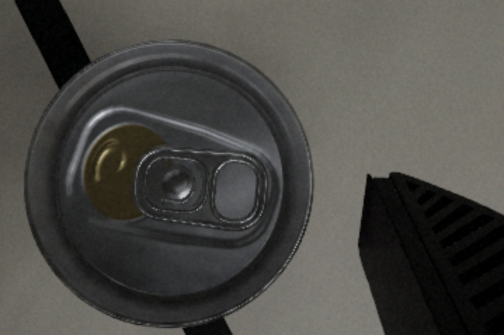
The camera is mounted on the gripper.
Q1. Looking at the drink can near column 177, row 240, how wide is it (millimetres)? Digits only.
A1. 55

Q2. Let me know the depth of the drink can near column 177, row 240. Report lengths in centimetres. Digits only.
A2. 11.3

